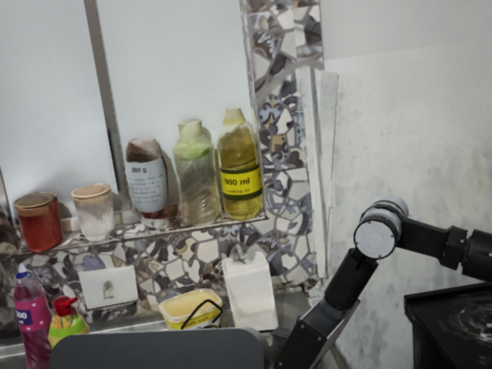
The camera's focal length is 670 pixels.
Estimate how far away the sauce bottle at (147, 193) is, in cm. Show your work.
True span ~ 19.8 cm
Opposite edges: (144, 136), (150, 229)
Span in the image = sqrt((150 - 144)**2 + (229 - 136)**2) = 93 px
Depth = focal length * true span / span in the image = 670 * 19.8 / 93 = 142.6 cm
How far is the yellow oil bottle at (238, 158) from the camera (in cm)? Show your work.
True span ~ 22.5 cm
Opposite edges: (233, 114), (245, 219)
Span in the image = sqrt((245 - 233)**2 + (219 - 114)**2) = 106 px
Depth = focal length * true span / span in the image = 670 * 22.5 / 106 = 142.2 cm
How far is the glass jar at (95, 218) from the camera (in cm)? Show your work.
True span ~ 11.9 cm
Opposite edges: (89, 184), (100, 239)
Span in the image = sqrt((100 - 89)**2 + (239 - 184)**2) = 56 px
Depth = focal length * true span / span in the image = 670 * 11.9 / 56 = 142.4 cm
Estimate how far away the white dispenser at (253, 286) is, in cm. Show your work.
True span ~ 9.1 cm
Opposite edges: (227, 291), (271, 284)
Span in the image = sqrt((271 - 227)**2 + (291 - 284)**2) = 45 px
Depth = focal length * true span / span in the image = 670 * 9.1 / 45 = 135.5 cm
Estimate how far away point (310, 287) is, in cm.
150.2
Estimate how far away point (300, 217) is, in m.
1.45
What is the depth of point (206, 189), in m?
1.41
